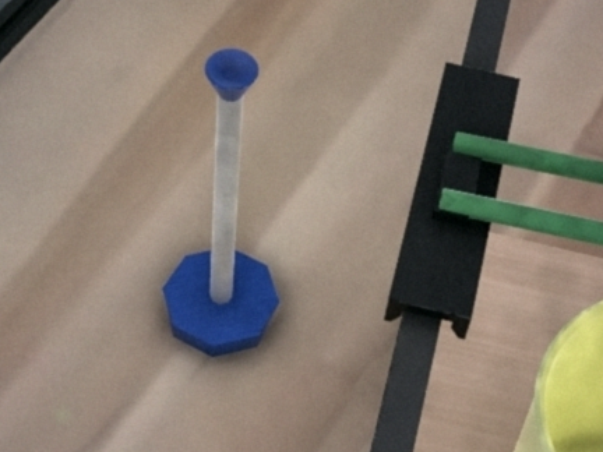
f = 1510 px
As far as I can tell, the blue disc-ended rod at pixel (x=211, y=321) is 22.9 in from the camera.
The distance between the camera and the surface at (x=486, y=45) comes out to 17.6 in.
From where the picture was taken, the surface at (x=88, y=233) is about 24.1 in away.
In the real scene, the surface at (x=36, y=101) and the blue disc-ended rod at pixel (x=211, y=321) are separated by 5.4 in, point to point.
